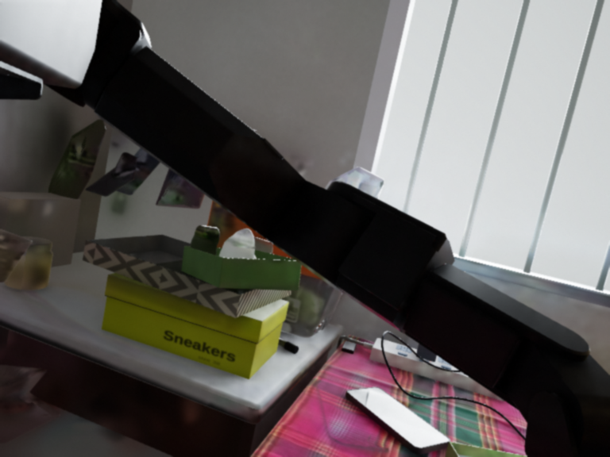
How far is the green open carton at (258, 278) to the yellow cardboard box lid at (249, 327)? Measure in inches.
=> 3.2
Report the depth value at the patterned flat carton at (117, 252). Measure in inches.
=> 33.3
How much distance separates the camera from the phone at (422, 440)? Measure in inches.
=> 26.6
